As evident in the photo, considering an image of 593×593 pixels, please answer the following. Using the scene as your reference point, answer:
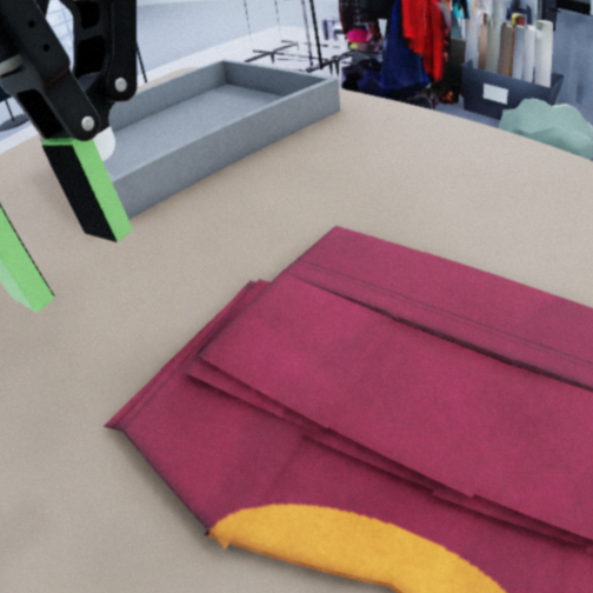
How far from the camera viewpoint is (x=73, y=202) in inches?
6.30

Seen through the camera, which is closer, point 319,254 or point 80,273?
point 319,254

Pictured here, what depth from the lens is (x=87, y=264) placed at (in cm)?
33.3

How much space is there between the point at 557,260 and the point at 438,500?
0.195 metres

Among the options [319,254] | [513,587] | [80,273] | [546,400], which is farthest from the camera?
[80,273]

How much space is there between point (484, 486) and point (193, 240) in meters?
0.257

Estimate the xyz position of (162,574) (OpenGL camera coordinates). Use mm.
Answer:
(-54, -120, -171)

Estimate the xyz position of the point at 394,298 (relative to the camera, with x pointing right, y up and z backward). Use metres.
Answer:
(0.055, -0.001, -0.259)

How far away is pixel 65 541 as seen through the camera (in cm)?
18.0

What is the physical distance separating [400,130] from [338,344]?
0.300 meters

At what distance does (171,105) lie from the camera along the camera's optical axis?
1.824 ft

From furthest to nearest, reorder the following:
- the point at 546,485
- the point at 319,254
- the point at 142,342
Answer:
1. the point at 319,254
2. the point at 142,342
3. the point at 546,485

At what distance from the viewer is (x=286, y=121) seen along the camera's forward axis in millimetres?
448

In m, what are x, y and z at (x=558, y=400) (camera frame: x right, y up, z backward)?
(0.127, -0.050, -0.201)

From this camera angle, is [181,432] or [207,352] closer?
[181,432]

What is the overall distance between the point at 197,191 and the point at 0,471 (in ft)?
0.906

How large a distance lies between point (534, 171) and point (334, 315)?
0.263 meters

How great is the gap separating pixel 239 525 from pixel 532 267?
0.240 metres

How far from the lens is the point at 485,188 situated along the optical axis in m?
0.362

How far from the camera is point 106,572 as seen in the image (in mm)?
170

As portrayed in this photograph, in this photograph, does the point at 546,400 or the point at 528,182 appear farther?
the point at 528,182

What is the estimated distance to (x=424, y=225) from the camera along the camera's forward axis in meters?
0.331

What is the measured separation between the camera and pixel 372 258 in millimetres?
291
